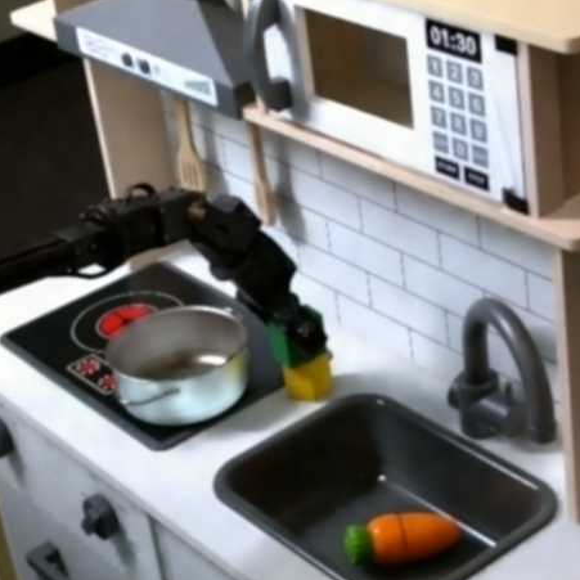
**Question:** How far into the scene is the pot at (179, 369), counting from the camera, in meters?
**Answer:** Approx. 1.45 meters

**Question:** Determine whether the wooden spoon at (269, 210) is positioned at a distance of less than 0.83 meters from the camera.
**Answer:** Nope

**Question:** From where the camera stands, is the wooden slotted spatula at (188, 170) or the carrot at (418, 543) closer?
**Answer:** The carrot

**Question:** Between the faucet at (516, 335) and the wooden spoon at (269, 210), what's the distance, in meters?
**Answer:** Approx. 0.34 meters

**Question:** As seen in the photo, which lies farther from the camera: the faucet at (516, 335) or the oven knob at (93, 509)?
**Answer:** The oven knob

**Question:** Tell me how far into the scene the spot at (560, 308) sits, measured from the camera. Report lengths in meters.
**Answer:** Approx. 1.11 meters

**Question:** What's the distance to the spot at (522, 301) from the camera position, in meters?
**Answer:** Approx. 1.26 meters

